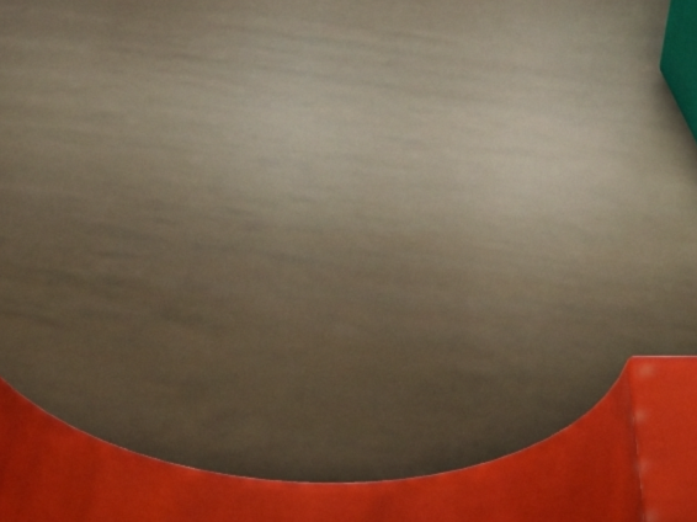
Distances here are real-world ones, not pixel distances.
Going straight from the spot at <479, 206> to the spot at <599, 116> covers 2.1 cm.
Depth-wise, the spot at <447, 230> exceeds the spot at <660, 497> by 7.3 cm.
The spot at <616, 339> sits 13.0 cm from the camera.
